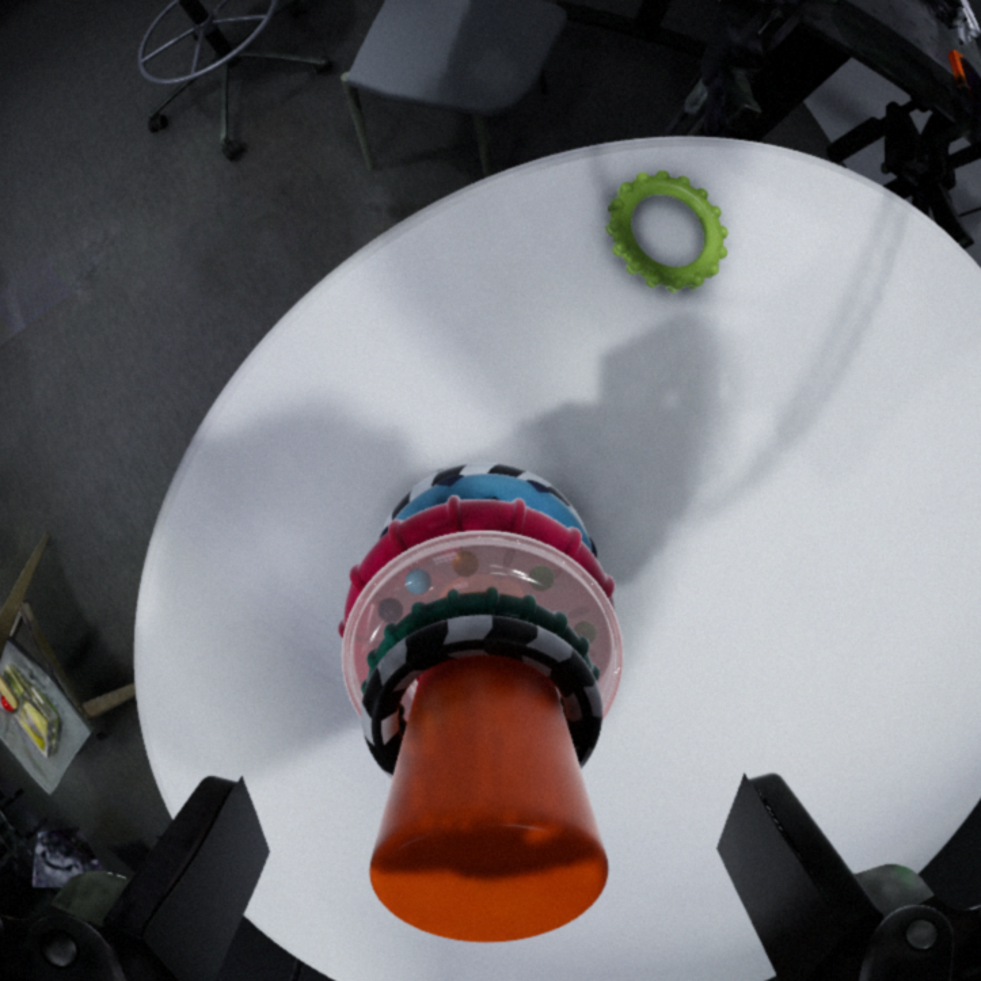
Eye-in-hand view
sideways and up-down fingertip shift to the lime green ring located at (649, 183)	85 mm right / 187 mm up.
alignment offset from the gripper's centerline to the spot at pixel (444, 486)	17 mm left / 37 mm up.
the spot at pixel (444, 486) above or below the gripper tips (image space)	Above.
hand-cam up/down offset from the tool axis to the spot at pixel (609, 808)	190 mm down.
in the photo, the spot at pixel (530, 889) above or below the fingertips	Below.
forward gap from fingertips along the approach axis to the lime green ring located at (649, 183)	164 mm.
